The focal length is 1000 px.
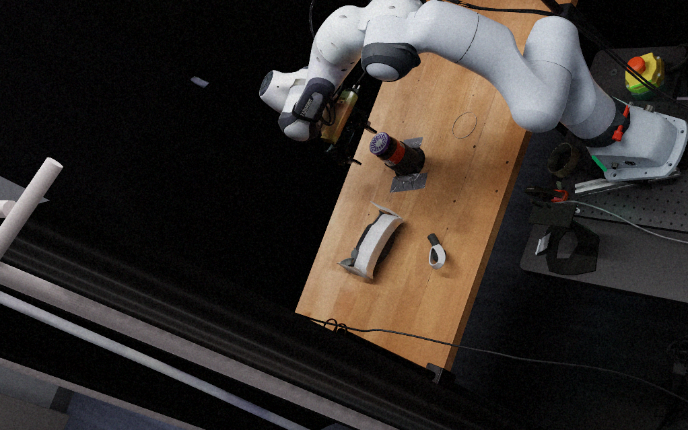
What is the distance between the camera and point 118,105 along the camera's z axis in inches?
105.94

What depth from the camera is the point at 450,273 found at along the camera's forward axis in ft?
8.306

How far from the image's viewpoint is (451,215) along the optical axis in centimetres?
261.1

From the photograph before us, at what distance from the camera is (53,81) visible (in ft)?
8.420

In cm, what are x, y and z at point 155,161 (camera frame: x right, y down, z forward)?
(-52.6, -15.0, 278.9)

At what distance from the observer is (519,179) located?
3.662 metres

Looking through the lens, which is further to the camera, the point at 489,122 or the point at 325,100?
the point at 489,122

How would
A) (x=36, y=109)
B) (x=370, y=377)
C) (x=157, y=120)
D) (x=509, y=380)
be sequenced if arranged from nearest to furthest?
(x=370, y=377) < (x=36, y=109) < (x=157, y=120) < (x=509, y=380)

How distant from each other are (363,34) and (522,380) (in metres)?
1.625

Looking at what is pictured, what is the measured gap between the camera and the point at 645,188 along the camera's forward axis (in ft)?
7.375

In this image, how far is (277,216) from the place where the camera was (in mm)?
3124

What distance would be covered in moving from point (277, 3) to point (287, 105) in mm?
821

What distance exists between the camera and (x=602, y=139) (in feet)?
7.129

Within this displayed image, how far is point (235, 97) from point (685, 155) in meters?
1.382

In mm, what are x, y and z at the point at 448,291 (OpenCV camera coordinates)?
(261, 191, 2513)

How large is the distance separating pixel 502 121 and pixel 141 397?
1.674 meters

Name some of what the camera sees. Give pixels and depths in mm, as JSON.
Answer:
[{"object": "dark cylindrical container", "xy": [398, 150], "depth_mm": 2714}, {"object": "vr headset", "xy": [369, 255], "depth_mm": 2635}, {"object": "tape roll", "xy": [571, 163], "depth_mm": 2388}]

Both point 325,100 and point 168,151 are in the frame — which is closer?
point 325,100
